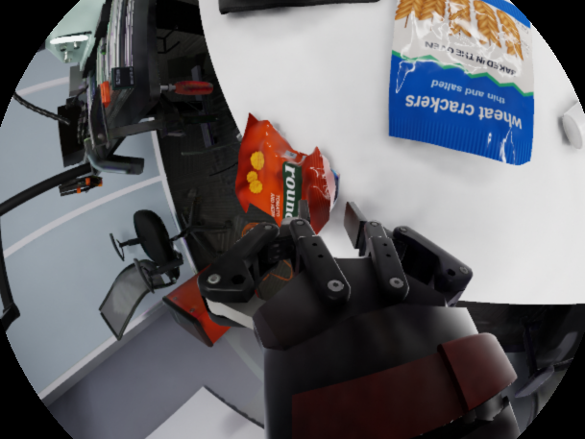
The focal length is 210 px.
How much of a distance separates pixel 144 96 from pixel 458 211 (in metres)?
0.391

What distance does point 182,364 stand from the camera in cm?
120.3

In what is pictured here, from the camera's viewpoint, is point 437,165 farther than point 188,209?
No

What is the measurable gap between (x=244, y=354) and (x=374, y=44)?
1.664 metres

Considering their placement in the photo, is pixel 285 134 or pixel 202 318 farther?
pixel 202 318

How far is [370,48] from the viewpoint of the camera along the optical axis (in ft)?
0.492

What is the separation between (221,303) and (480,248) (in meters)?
0.246

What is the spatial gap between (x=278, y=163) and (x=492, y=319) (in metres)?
1.459

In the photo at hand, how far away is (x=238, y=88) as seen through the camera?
0.240 m

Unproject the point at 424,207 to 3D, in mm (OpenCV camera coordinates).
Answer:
(133, -12, 188)

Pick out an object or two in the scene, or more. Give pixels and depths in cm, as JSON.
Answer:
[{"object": "red snack bag", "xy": [281, 178], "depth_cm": 22.1}, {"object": "blue snack bag", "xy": [486, 78], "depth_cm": 9.1}, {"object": "chair", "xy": [125, 284], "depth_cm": 122.5}]

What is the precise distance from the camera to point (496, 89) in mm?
88

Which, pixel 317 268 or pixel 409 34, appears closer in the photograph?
pixel 317 268

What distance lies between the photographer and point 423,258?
104 mm

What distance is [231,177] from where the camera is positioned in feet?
4.421

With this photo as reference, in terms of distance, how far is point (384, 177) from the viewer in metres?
0.199

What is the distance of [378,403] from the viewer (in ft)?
0.076

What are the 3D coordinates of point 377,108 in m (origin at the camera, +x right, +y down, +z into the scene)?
(0.081, -0.107, 0.175)
